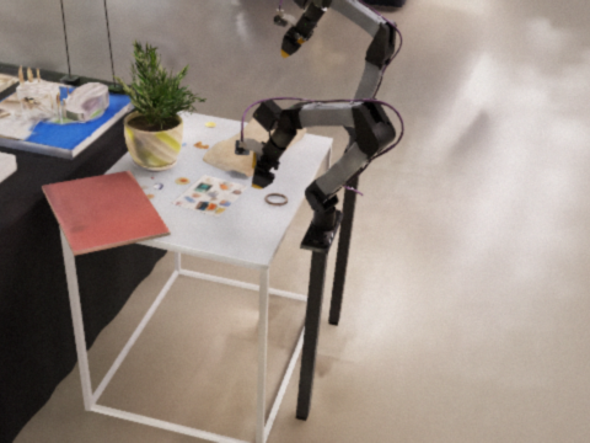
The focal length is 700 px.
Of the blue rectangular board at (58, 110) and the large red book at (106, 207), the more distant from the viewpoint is the blue rectangular board.
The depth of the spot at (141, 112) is 222 centimetres.
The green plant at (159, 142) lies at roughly 216 centimetres from the camera.
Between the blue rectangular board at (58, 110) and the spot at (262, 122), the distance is 92 centimetres.
